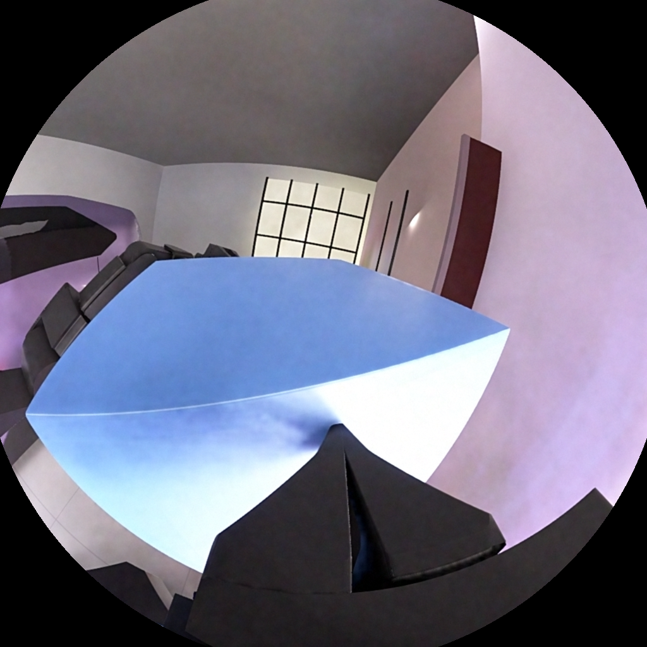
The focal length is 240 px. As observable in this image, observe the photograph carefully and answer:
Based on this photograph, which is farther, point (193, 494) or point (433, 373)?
point (433, 373)

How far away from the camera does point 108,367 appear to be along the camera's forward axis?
61 millimetres

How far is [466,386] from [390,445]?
76 mm

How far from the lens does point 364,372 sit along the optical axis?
3.35 inches

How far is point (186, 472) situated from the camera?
6.4cm

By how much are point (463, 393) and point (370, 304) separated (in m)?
0.100

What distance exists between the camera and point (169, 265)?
0.233m

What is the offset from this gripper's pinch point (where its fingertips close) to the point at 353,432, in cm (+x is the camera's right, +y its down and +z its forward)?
(0.8, 0.1, 0.3)

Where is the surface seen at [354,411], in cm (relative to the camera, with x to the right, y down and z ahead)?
(1.3, 3.6, 9.0)

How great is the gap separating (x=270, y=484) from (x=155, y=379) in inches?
2.65

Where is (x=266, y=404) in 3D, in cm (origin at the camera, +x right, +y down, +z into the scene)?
(-1.7, 2.5, 6.8)

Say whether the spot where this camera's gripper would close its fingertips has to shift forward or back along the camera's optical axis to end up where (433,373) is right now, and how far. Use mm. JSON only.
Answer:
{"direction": "forward", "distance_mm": 17}

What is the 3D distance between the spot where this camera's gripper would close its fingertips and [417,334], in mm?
69

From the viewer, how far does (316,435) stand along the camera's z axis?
86mm

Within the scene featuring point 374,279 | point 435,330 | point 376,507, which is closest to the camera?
point 376,507

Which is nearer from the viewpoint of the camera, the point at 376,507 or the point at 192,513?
the point at 376,507

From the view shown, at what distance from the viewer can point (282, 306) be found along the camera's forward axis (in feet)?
0.462

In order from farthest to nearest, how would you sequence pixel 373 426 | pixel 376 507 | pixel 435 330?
1. pixel 435 330
2. pixel 373 426
3. pixel 376 507

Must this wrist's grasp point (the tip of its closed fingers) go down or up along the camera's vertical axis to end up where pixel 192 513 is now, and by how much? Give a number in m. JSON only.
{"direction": "down", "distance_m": 0.042}

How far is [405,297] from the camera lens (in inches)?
7.80

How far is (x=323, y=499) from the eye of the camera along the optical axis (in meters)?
0.035

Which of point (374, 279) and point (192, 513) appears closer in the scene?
point (192, 513)

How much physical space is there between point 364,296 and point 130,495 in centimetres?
19.5

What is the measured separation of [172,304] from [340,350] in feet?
0.342

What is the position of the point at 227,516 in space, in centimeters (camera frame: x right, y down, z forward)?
(-4.9, 9.9, 8.6)

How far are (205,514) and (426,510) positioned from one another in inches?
4.30

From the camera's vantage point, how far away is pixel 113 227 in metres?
1.134
